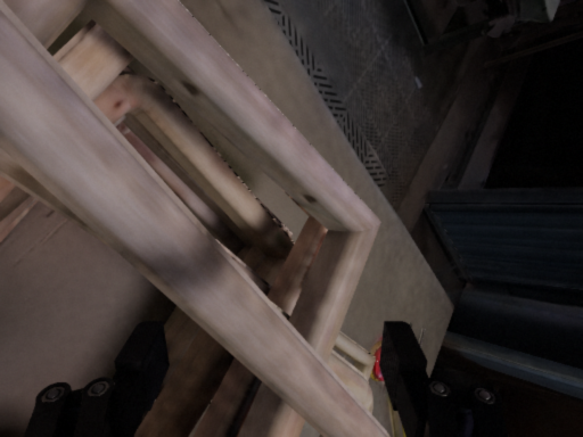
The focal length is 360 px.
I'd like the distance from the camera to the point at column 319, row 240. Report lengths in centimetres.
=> 40.7 cm
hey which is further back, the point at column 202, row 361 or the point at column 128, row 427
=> The point at column 202, row 361
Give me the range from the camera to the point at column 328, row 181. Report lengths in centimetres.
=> 28.7 cm
